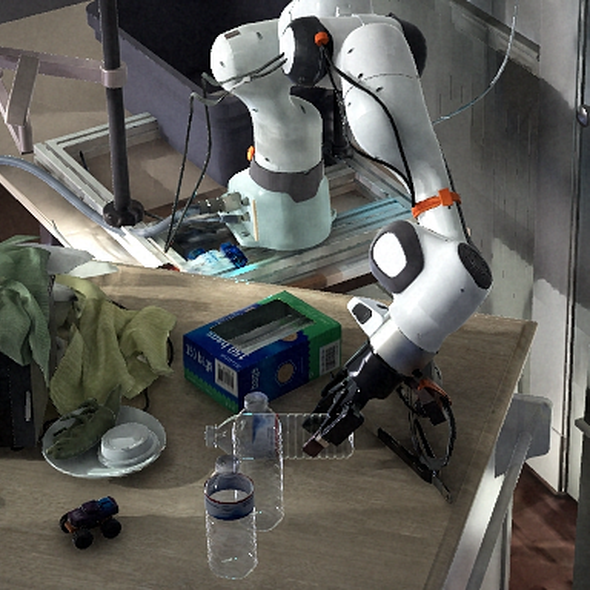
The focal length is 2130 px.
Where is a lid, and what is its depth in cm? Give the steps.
Pixel: (126, 438)
Endpoints: (98, 455), (156, 435)
Span in the image = √((156 − 98)² + (455 − 435)²) = 61 px
True span ≈ 8.5 cm
Depth = focal length × true span ÷ span in the image = 2130 × 8.5 ÷ 61 = 296.8 cm
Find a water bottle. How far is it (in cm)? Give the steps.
Pixel: (222, 490)
Endpoints: (206, 524), (254, 522)
Span in the image = √((254 − 206)² + (524 − 522)²) = 48 px
True span ≈ 6.2 cm
Depth = focal length × true span ÷ span in the image = 2130 × 6.2 ÷ 48 = 275.1 cm
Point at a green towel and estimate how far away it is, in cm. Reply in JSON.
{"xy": [14, 297], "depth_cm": 292.0}
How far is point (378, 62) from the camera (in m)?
2.96
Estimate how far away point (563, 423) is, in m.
4.24
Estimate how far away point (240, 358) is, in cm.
301.2
